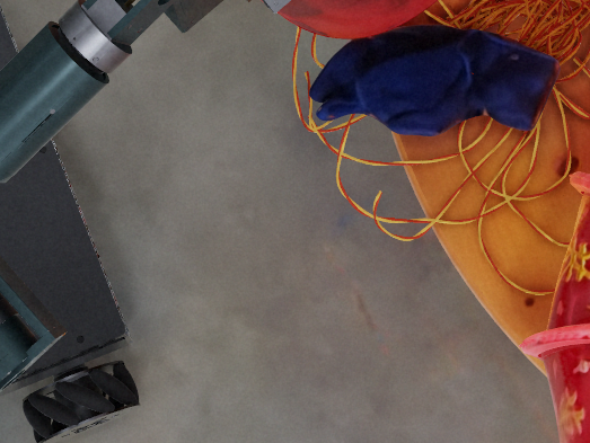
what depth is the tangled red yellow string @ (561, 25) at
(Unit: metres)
1.44
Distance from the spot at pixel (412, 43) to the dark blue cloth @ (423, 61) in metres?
0.02
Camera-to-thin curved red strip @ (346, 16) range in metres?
1.25
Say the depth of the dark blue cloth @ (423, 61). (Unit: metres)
1.38
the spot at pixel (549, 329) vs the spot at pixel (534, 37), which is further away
spot at pixel (534, 37)
